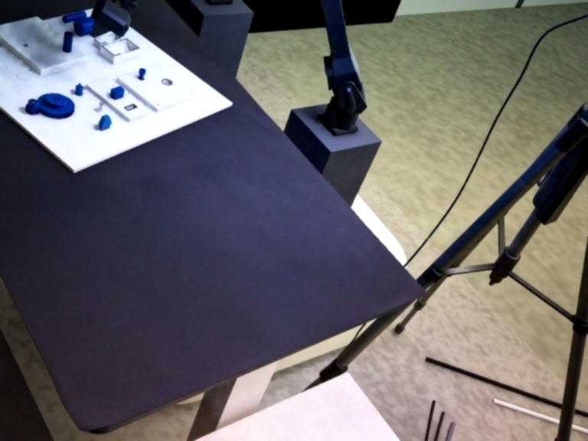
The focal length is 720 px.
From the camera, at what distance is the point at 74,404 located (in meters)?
0.862

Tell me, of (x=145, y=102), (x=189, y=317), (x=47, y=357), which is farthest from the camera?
(x=145, y=102)

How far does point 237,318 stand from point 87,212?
0.935 feet

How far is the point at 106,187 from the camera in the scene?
1.146 meters

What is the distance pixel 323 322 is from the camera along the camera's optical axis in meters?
1.074

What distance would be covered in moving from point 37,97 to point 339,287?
615 mm

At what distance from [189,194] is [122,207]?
0.118 metres

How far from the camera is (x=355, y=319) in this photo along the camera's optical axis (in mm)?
1098

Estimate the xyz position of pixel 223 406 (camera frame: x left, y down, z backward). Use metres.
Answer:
(0.109, 0.289, -1.118)

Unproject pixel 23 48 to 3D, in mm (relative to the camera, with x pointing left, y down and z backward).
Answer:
(493, -313, -1315)

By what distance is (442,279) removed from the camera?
176.0cm

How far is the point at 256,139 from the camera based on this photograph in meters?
1.357

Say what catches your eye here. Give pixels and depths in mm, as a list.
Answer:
- large blue gear [47,99]: 1219 mm
- light stand [560,175]: 1147 mm

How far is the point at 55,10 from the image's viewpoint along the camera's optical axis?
147.7cm

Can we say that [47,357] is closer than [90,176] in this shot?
Yes

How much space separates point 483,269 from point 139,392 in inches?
26.25

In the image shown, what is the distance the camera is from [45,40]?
1354 mm

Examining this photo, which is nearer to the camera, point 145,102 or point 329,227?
point 329,227
